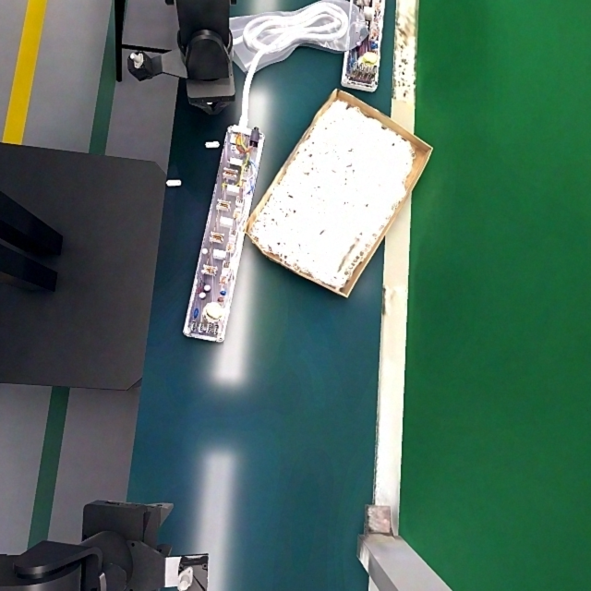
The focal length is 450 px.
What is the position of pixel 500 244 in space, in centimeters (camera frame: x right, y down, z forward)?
(35.4, -8.8, 77.9)

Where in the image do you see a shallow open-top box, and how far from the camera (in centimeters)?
[407,136], 74.6 centimeters

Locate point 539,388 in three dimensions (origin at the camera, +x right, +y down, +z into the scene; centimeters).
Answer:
(40.6, 15.4, 75.2)

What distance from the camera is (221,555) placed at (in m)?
0.645

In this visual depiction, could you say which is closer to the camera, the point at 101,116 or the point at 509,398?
the point at 509,398

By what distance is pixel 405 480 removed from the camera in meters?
0.700

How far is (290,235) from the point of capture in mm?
700

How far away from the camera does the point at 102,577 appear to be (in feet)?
1.241

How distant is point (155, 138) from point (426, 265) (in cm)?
108.2

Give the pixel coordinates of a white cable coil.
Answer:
[339,17]

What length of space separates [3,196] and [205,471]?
2.098ft

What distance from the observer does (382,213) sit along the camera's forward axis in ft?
2.379

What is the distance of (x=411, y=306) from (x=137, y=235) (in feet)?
2.518

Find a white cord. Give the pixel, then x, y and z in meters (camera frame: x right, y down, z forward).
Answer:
(245, 122), at (-0.079, -0.273, 0.712)

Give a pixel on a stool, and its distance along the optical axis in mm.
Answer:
[119, 5], 1223 mm

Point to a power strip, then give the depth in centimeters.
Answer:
(360, 67), 73.8 centimeters

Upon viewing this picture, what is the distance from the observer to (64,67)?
1.457 meters

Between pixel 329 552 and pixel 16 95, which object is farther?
pixel 16 95

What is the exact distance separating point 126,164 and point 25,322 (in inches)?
18.70

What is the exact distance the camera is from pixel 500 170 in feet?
2.619

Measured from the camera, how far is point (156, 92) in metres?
1.489

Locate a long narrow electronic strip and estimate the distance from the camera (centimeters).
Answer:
[236,171], 69.4 centimeters

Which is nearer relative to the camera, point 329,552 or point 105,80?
point 329,552
